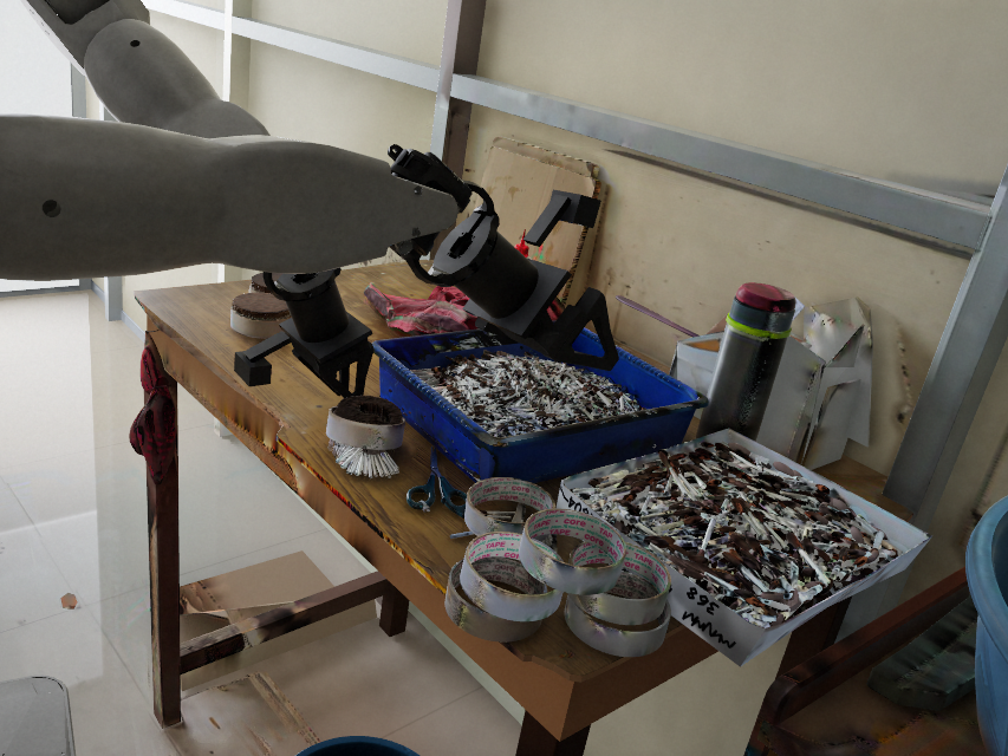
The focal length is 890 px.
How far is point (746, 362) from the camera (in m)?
0.989
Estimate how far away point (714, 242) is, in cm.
120.1
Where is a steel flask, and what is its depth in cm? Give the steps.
Position in the image: (750, 352)
Edge pixels: (731, 429), (769, 284)
Apparent size = sqrt((769 - 731)^2 + (429 - 284)^2) = 150 px
Real size: about 16.7 cm
Distance = focal length * real size / apparent size = 890 * 16.7 / 150 = 99.1 cm
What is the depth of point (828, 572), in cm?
80.6
